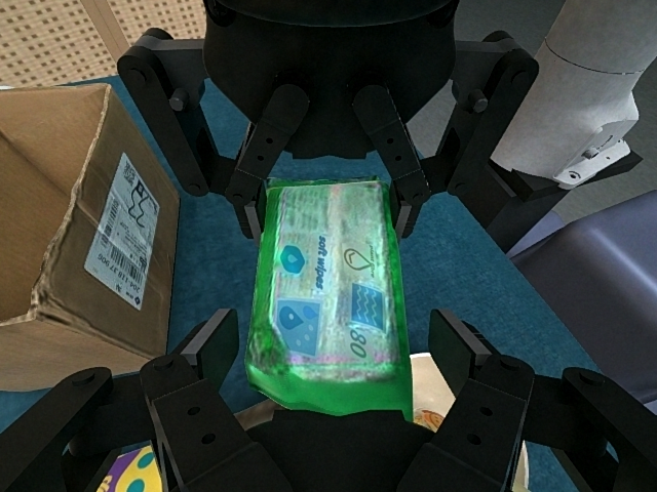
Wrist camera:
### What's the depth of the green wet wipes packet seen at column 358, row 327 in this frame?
roughly 131 millimeters

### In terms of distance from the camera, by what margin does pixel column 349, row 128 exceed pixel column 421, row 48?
roughly 21 millimeters

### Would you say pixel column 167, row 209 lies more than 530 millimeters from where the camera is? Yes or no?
no

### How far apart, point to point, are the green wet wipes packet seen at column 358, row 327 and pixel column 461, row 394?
roughly 66 millimeters

